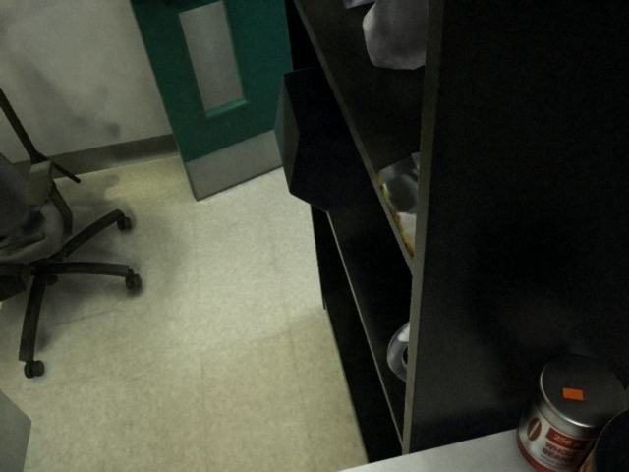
Prompt: I want to know how far pixel (481, 253) is from the office chair seen at (27, 216). (Unit: feet) Answer in JSON.
Response: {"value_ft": 4.6}

Prompt: How far from the camera would you say pixel (481, 253) is? (Unit: feet) Answer in JSON.
Response: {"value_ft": 1.6}

Prompt: When you look at this picture and think about how far things are from the camera, which would you say is nearer, the office chair seen at (27, 216) or pixel (180, 51)? Answer in JSON.
Response: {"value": "office chair seen at (27, 216)"}

Prompt: What distance separates pixel (484, 108) from the camera? (Unit: feet) Answer in JSON.
Response: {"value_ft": 1.2}

Prompt: Next: pixel (376, 420) or pixel (346, 294), which is closer to the camera? Answer in JSON.
Response: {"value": "pixel (376, 420)"}

Prompt: Estimate the camera's range to pixel (254, 104). (Unit: feet) Answer in JSON.
Response: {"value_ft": 7.3}

Prompt: Find the distance between pixel (517, 222) and the camera. (Unit: feet) Answer in JSON.
Response: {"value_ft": 1.5}

Prompt: Measure pixel (517, 222) to pixel (254, 104), straight line. (Unit: feet) Answer in JSON.
Response: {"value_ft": 6.2}

